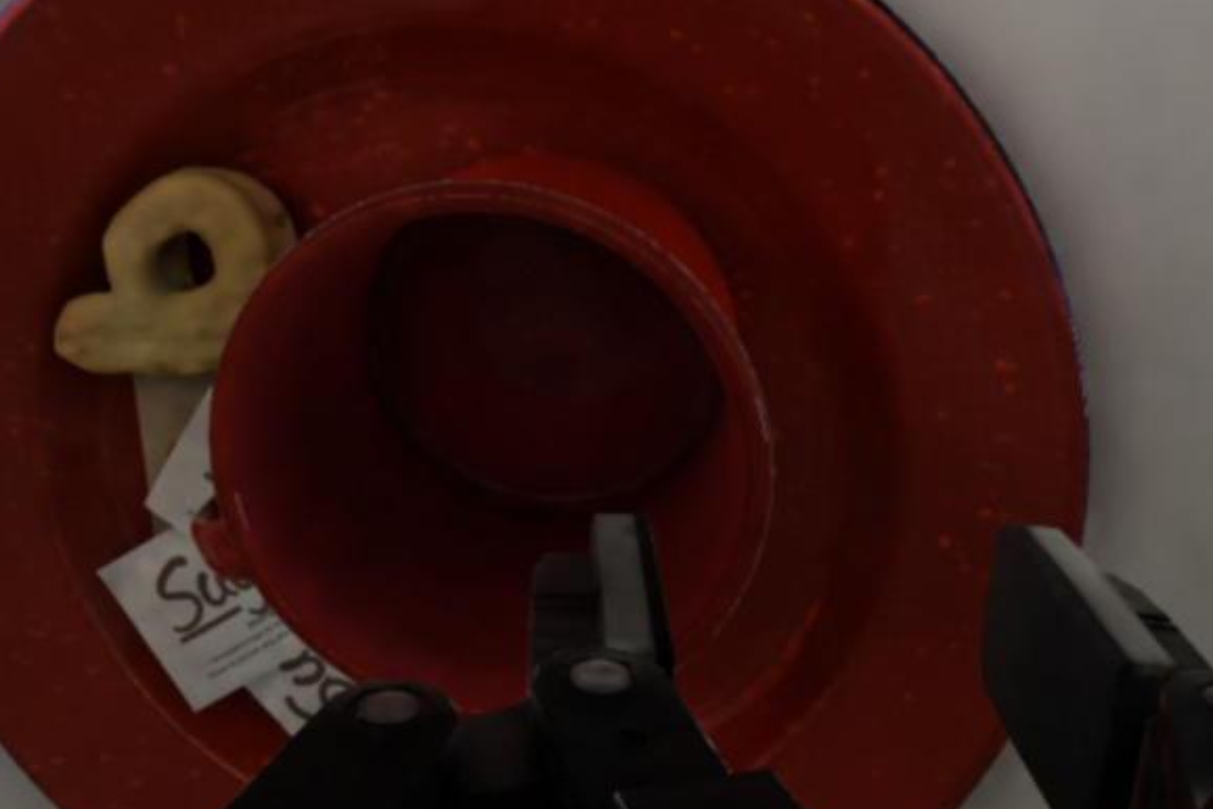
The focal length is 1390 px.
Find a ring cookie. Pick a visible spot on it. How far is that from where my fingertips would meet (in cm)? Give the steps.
Where the fingertips would meet: at (807, 595), depth ≈ 16.9 cm
Ring cookie: at (145, 267), depth ≈ 29.4 cm
Ahead = object depth - fingertip depth = 29.4 - 16.9 = 12.5 cm
Right of the fingertips ≈ -11.5 cm
Down from the fingertips ≈ -5.1 cm
Straight-line distance = √(ahead² + right² + down²) = √(12.5² + (-11.5)² + (-5.1)²) = 17.7 cm
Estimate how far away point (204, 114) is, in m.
0.29
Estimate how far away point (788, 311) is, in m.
0.29
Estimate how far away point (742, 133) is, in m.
0.27
